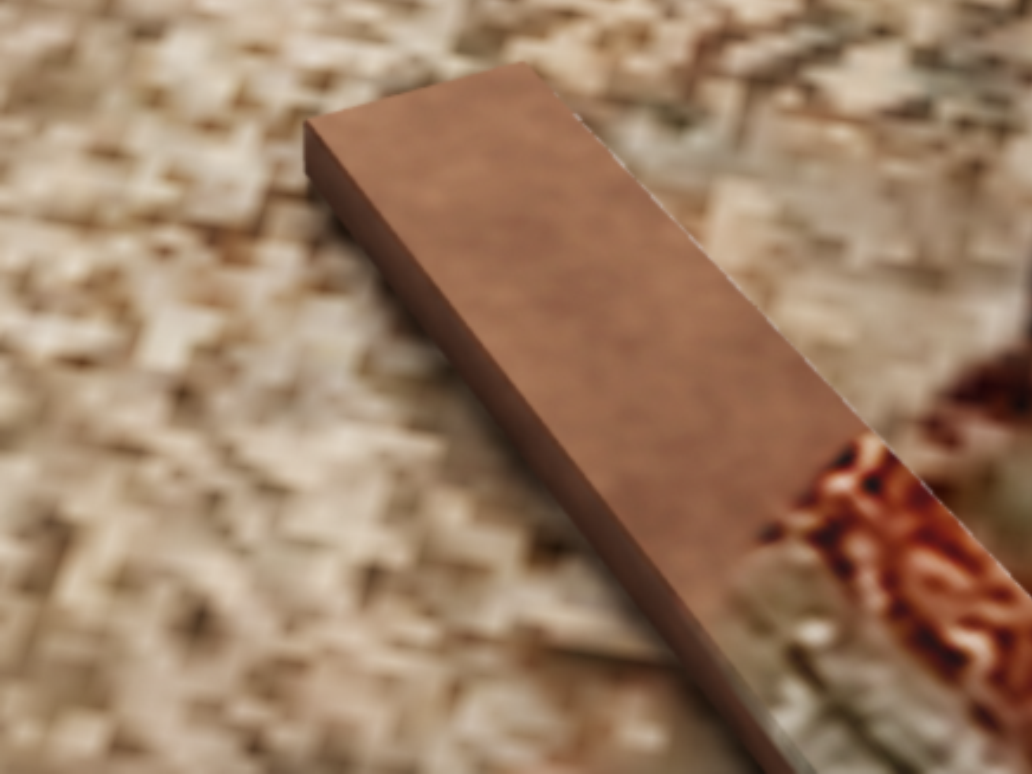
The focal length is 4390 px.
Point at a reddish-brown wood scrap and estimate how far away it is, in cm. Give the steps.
Position in the image: (701, 484)
Endpoints: (610, 571), (820, 374)
Size in the image = √((820 - 610)² + (571 - 374)²) = 288 px
Real size ≈ 3.4 cm
Depth = focal length · real size / size in the image = 4390 · 3.4 / 288 = 51.8 cm
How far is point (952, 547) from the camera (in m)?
0.49
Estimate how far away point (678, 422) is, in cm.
50.1
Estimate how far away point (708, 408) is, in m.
0.50
